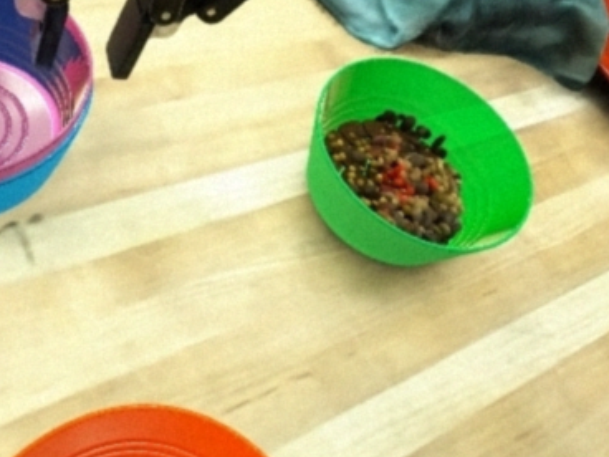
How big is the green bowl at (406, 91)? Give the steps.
Real size ≈ 12.0 cm
Edges: (309, 147), (532, 184)
Size in the image = sqrt((532 - 309)^2 + (184 - 147)^2) = 226 px
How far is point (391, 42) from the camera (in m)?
0.393
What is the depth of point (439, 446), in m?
0.250
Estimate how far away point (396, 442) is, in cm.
24.6
